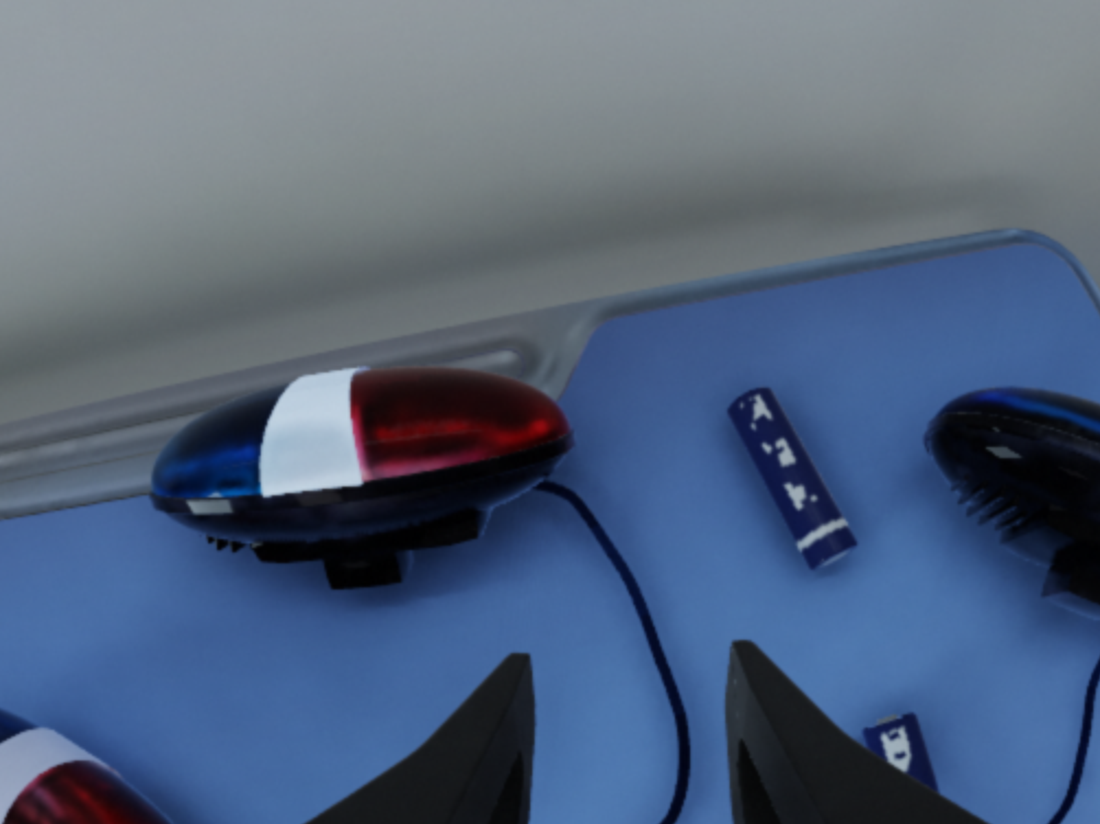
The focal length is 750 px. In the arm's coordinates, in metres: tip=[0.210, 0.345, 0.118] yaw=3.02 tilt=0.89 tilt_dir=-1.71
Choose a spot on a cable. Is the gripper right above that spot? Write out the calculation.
Cable: pixel (675, 704)
Where the gripper would land: (622, 712)
Error right in the image ≈ 0.013 m
Error up in the image ≈ 0.002 m
Image right, in the arm's axes = (cos(yaw), sin(yaw)) = (cos(3.02), sin(3.02)) = (-0.993, 0.121)
Image up, in the arm's axes = (-sin(yaw), cos(yaw)) = (-0.121, -0.993)
Move = error right * image right + error up * image up = 0.013 * (-0.993, 0.121) + 0.002 * (-0.121, -0.993) = (-0.013, 0.000) m
New position = tip + move = (0.210, 0.345) + (-0.013, 0.000) = (0.197, 0.345) m
Distance to move = sqrt((-0.013)^2 + 0.000^2) = 0.013 m
Lined up (within 0.02 m)? 0.013 < 0.02, so yes
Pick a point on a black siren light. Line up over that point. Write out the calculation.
Black siren light: pixel (1037, 485)
Where the gripper would land: (622, 712)
Error right in the image ≈ 0.095 m
Error up in the image ≈ 0.042 m
Image right, in the arm's axes = (cos(yaw), sin(yaw)) = (cos(3.02), sin(3.02)) = (-0.993, 0.121)
Image up, in the arm's axes = (-sin(yaw), cos(yaw)) = (-0.121, -0.993)
Move = error right * image right + error up * image up = 0.095 * (-0.993, 0.121) + 0.042 * (-0.121, -0.993) = (-0.099, -0.030) m
New position = tip + move = (0.210, 0.345) + (-0.099, -0.030) = (0.111, 0.315) m
Distance to move = sqrt((-0.099)^2 + (-0.030)^2) = 0.103 m
Lined up before moving (within 0.02 m)? 0.103 >= 0.02, so no
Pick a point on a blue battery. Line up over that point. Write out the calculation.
Blue battery: pixel (789, 496)
Where the gripper would land: (622, 712)
Error right in the image ≈ 0.041 m
Error up in the image ≈ 0.052 m
Image right, in the arm's axes = (cos(yaw), sin(yaw)) = (cos(3.02), sin(3.02)) = (-0.993, 0.121)
Image up, in the arm's axes = (-sin(yaw), cos(yaw)) = (-0.121, -0.993)
Move = error right * image right + error up * image up = 0.041 * (-0.993, 0.121) + 0.052 * (-0.121, -0.993) = (-0.047, -0.047) m
New position = tip + move = (0.210, 0.345) + (-0.047, -0.047) = (0.163, 0.298) m
Distance to move = sqrt((-0.047)^2 + (-0.047)^2) = 0.066 m
Lined up before moving (within 0.02 m)? 0.066 >= 0.02, so no
